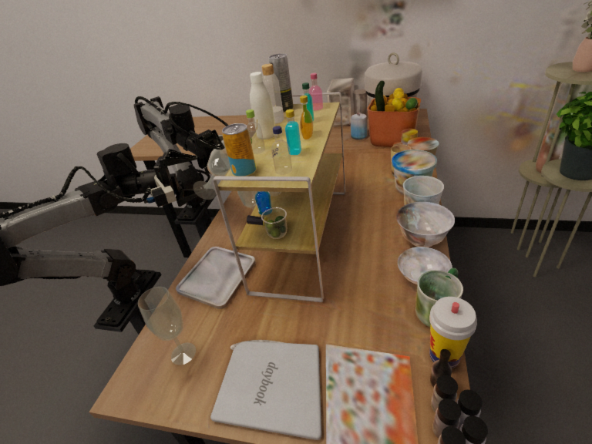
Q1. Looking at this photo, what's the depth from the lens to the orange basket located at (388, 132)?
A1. approximately 59.9 inches

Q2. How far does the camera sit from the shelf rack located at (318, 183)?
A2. approximately 42.5 inches

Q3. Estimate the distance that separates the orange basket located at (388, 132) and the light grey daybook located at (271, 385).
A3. approximately 44.8 inches

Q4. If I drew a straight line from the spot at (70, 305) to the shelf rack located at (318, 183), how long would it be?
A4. approximately 72.3 inches

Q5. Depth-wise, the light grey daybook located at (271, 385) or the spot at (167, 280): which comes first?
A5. the light grey daybook located at (271, 385)

